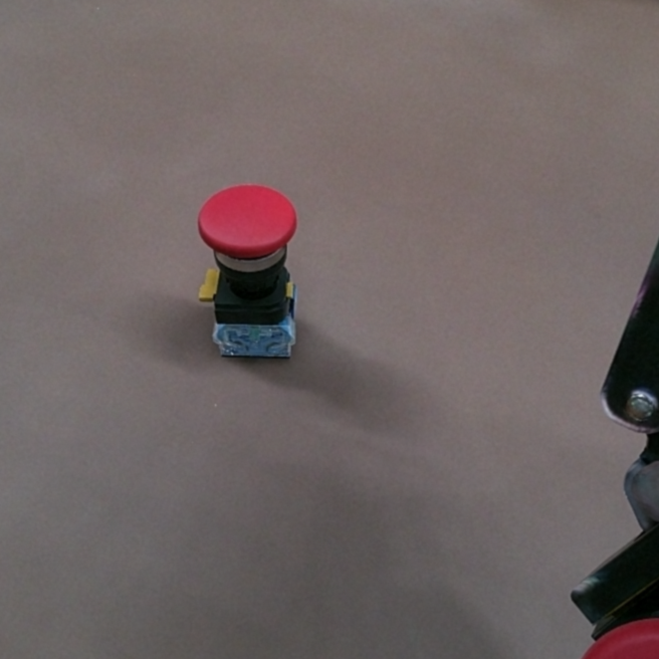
What's the depth to point [333, 624]?
20.4 cm

What depth would a depth sensor at the camera report for point [192, 131]?
37.7 cm

Looking at this photo, what's the depth of point [404, 86]?
42.3 cm

Which of point [69, 411] and point [648, 284] is at the front, depth-wise?
point [648, 284]

What's the spatial distance between point [468, 271] and point [404, 86]?
18.9 cm

What's the distance to point [468, 271] from the camera position?
31.0 cm

I'd like the distance from the camera to point [141, 381].
25.9 cm

